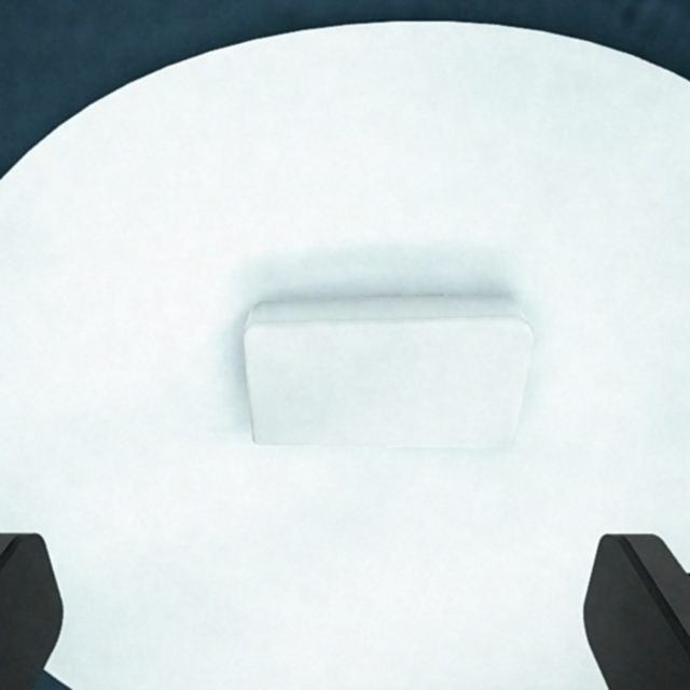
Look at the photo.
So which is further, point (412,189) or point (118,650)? point (118,650)
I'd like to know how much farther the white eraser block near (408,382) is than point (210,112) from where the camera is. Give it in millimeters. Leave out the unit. 24
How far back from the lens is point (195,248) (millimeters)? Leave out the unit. 106
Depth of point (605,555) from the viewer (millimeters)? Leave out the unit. 83
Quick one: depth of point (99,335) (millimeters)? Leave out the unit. 114
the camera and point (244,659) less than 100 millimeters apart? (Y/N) N
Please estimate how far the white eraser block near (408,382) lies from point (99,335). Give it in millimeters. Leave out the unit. 64
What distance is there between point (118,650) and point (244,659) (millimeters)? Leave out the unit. 36
